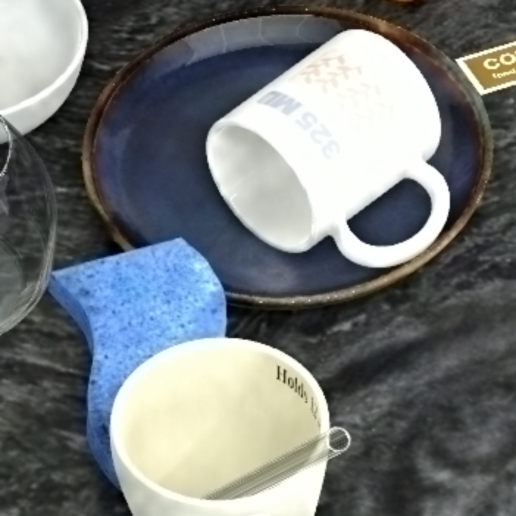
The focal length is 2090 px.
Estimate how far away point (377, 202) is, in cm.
112.5
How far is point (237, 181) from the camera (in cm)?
110.2
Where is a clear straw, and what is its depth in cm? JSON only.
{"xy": [282, 471], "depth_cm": 85.5}
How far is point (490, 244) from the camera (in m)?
1.12
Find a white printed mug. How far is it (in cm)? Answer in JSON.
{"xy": [313, 133], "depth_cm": 104.5}
